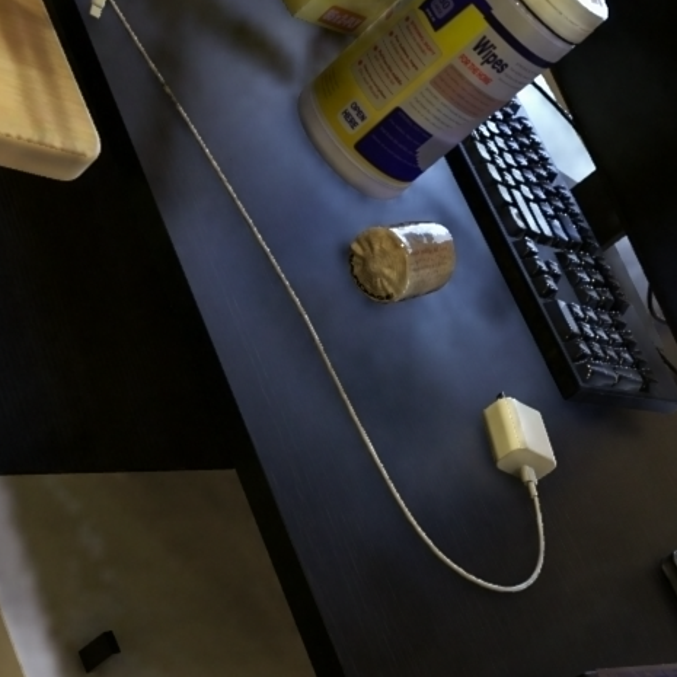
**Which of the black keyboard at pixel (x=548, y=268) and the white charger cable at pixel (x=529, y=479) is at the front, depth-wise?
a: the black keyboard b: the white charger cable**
b

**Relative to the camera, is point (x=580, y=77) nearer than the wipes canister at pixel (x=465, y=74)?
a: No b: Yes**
a

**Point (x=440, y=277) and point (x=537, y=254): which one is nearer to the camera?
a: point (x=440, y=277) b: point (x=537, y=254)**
a

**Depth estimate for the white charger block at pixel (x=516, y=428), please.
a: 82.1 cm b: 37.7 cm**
a

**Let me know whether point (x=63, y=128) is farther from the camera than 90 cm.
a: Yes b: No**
b

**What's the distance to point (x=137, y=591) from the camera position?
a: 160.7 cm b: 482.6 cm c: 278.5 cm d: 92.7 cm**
d

